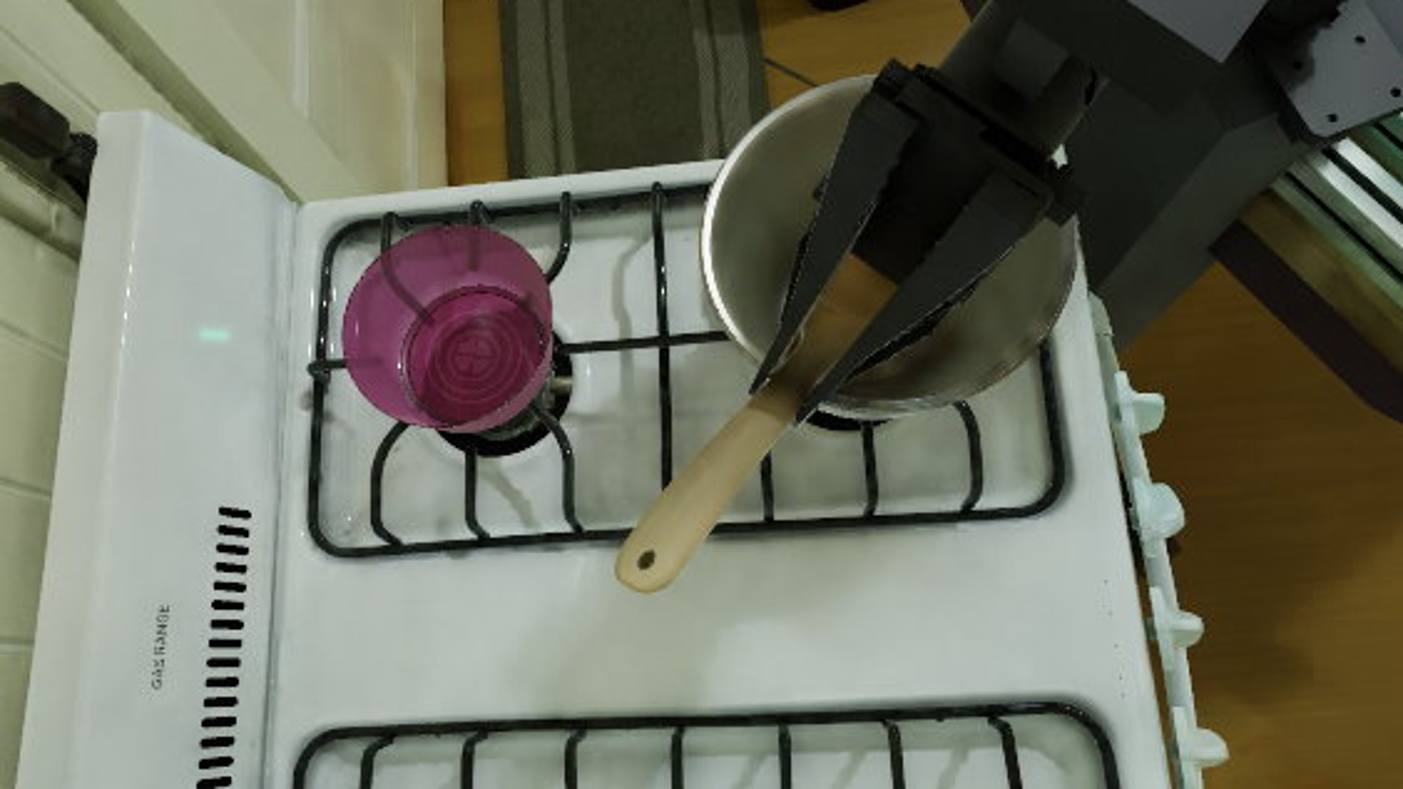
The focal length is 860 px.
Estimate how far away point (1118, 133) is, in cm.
62.9
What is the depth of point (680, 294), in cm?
57.1
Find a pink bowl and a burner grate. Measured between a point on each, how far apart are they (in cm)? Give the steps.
Pink bowl: at (483, 294), depth ≈ 52.5 cm
Burner grate: at (580, 536), depth ≈ 51.5 cm
Gap in the image plane ≈ 15.9 cm
Depth gap = 52.5 − 51.5 = 1.0 cm
Total distance = √(gap in the image plane² + depth gap²) = √(15.9² + 1.0²) = 15.9 cm
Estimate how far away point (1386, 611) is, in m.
1.325
